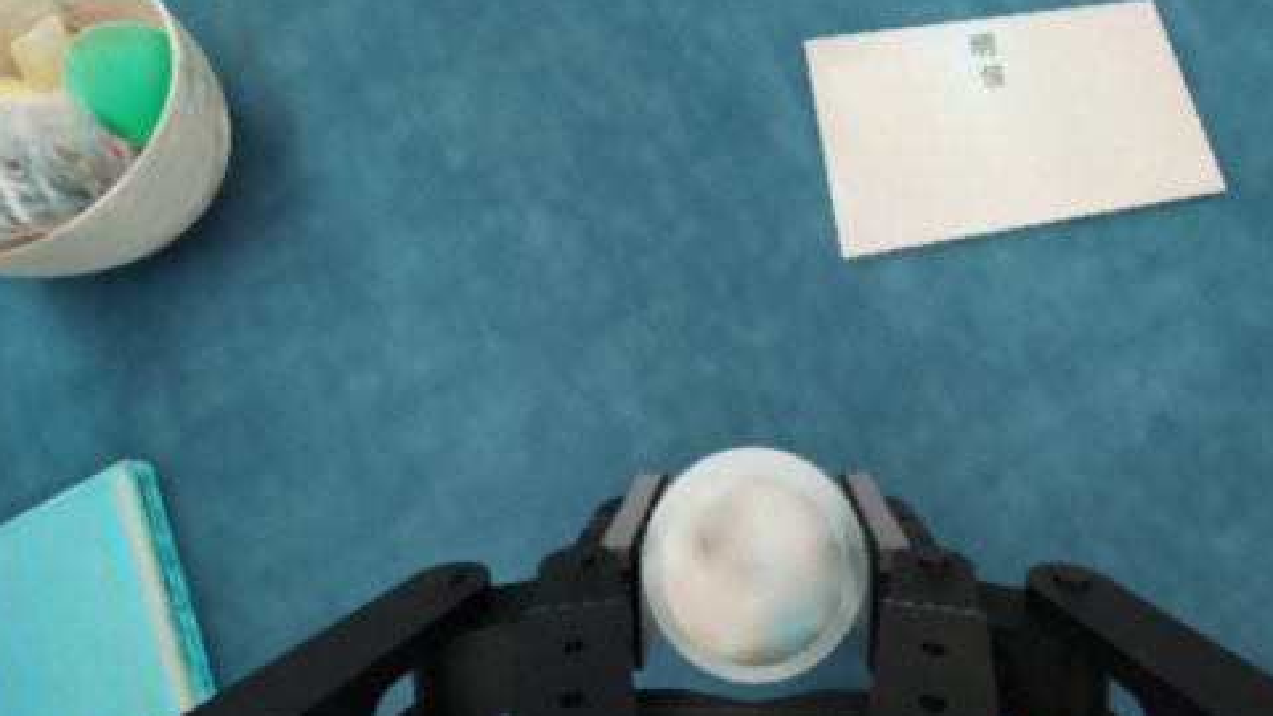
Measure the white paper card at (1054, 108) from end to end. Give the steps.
Physical size ≈ 14.1 cm
Endpoints: (824, 149), (1185, 85)
Size in the image = √((1185 − 824)² + (149 − 85)²) = 367 px
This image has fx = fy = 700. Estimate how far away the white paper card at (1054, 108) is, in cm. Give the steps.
Distance from the camera = focal length × physical size / size in the image = 700 × 14.1 / 367 = 26.9 cm
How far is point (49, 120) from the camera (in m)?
0.230
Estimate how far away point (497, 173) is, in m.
0.273
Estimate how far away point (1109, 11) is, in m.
0.278
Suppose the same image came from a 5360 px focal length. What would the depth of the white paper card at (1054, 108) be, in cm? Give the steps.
Distance from the camera = focal length × physical size / size in the image = 5360 × 14.1 / 367 = 205.9 cm
